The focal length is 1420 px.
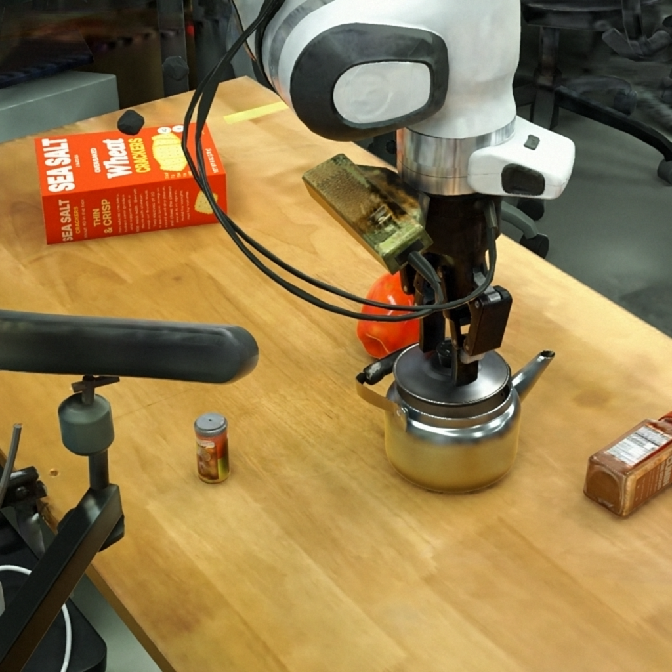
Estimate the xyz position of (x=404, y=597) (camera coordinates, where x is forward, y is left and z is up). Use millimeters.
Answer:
(1065, -52, -197)

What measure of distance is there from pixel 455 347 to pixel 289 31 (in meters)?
0.292

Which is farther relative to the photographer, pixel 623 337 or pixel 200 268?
pixel 200 268

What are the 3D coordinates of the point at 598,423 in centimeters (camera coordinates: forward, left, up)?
(124.2, -23.0, -7.7)

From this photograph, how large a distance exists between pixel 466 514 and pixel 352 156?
661 millimetres

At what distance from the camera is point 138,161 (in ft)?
5.096

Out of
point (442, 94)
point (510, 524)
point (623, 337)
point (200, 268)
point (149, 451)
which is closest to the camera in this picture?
point (442, 94)

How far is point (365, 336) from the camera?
51.52 inches

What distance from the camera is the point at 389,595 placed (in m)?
1.068

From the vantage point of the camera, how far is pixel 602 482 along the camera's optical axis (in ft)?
3.736

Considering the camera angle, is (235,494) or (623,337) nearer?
(235,494)

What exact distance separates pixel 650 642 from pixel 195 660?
327mm

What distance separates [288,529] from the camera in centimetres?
113.2

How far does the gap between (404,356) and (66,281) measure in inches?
17.16

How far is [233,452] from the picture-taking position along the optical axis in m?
1.217

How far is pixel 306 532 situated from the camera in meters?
1.129

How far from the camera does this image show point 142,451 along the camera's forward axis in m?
1.220
